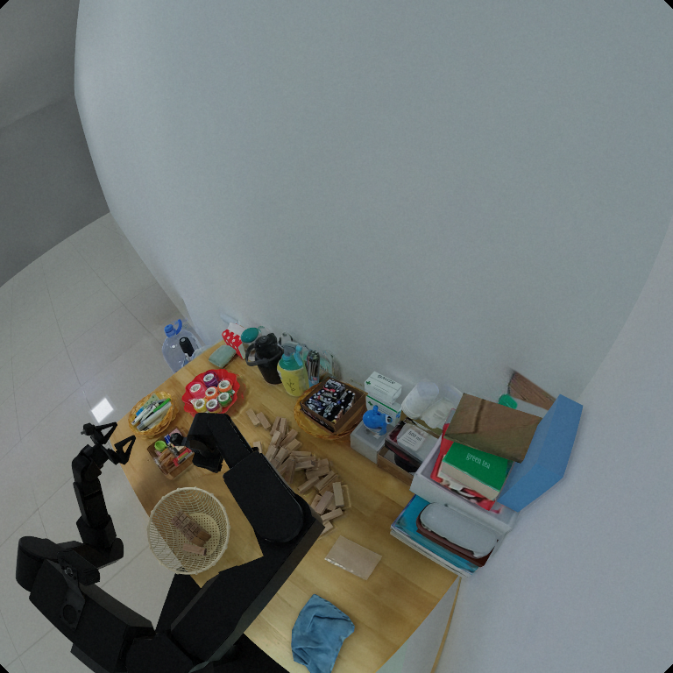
please estimate depth for the blue cloth at (x=316, y=648) approx. 489 millimeters
Straight-line distance, the tea box at (x=486, y=467) to the blue cloth at (x=316, y=648)? approx. 563 millimeters
How far away does the blue rectangular slab at (x=555, y=446) sit from the point where this was shot? approx. 413 millimeters
Camera-to-tea box at (x=486, y=467) range? approx. 530 millimeters
At what distance from the camera does point (x=437, y=402) appear? approx. 744 millimeters
Looking from the camera, how much further away is point (x=194, y=507) than point (x=225, y=643)? approx. 442 millimeters
what is distance of point (x=251, y=349) to the camera approx. 1089 millimeters
What's the distance to point (x=250, y=513) from the camera position? approx. 444 millimeters
